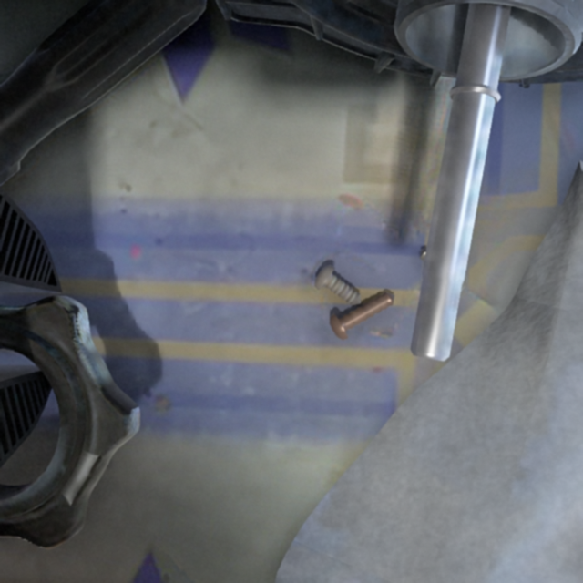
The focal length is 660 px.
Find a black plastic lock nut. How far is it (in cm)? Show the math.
Location: (58, 502)
Opposite edges: (70, 298), (70, 538)
Apparent span = 538 - 298 = 240 px
True span ~ 6.1 cm
Depth = focal length * true span / apparent span = 660 * 6.1 / 240 = 16.8 cm
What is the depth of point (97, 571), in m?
0.204
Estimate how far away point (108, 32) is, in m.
0.190
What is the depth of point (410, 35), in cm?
13.6
